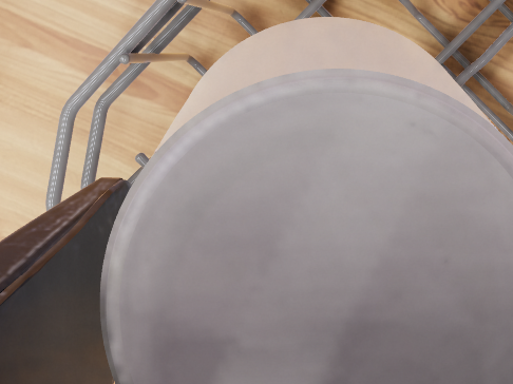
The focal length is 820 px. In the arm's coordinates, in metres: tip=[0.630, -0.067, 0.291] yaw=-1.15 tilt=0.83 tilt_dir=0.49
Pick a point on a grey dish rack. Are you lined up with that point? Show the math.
Grey dish rack: pixel (130, 49)
Spot straight below the gripper: (371, 99)
Offset right in the picture ≈ -0.081 m
Offset up in the picture ≈ 0.023 m
Picture right, in the arm's axes = (cos(yaw), sin(yaw)) = (cos(-1.15), sin(-1.15)) = (0.408, -0.913)
Picture up, in the arm's axes = (-sin(yaw), cos(yaw)) = (0.913, 0.408)
Move = offset right × picture right + offset up × picture up = -0.081 × (0.408, -0.913) + 0.023 × (0.913, 0.408) = (-0.012, 0.083) m
New position = tip + move = (0.630, -0.067) + (-0.012, 0.083) = (0.618, 0.016) m
Length of the move = √((-0.012)² + 0.083²) = 0.084 m
Lined up (within 0.02 m)? 0.084 ≥ 0.02, so no
